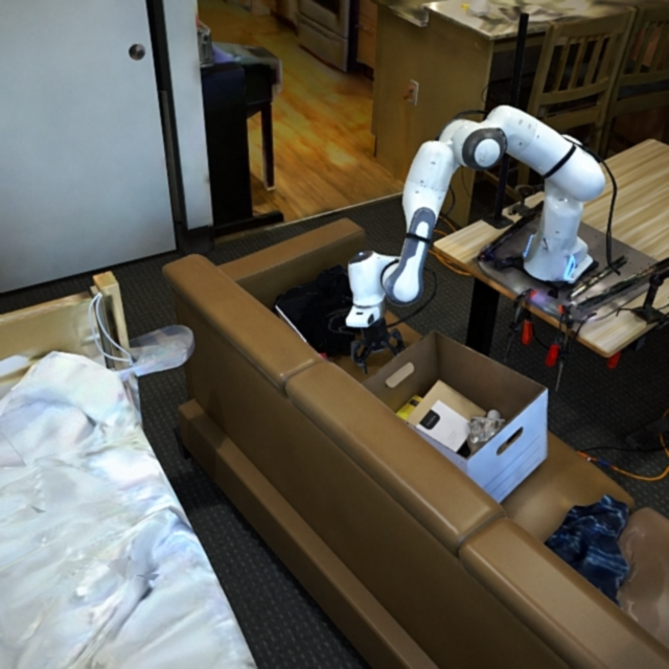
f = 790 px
range to the bar chair @ (551, 92): 11.5 ft.
camera-to-spot at pixel (120, 286) distance: 11.8 ft.
the spot at pixel (326, 417) depth: 5.8 ft.
